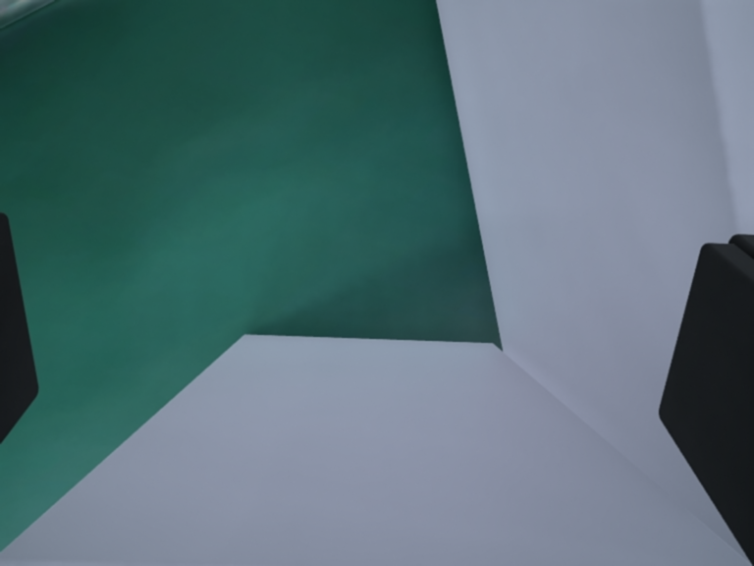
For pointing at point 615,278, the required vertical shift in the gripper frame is down.
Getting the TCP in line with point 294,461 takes 0.6 in to the left and 2.3 in down.
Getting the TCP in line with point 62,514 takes 1.9 in to the left and 1.8 in down.
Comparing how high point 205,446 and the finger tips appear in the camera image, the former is lower.
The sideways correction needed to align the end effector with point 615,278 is 2.1 in to the right.
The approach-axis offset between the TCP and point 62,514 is 0.8 in.
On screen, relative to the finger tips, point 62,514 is lower.
